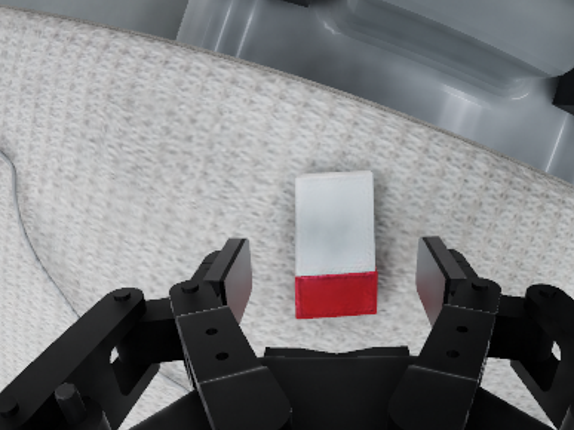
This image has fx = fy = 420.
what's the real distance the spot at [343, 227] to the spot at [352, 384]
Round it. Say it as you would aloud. Four inches
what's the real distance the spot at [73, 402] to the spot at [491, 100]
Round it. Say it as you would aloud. Twenty-two inches
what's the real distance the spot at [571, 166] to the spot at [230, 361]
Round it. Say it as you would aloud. Twenty-four inches
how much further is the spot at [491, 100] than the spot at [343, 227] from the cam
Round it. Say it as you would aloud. Twelve inches
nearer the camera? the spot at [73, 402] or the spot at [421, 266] The spot at [73, 402]
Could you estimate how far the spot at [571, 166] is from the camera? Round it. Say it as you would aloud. Twenty inches
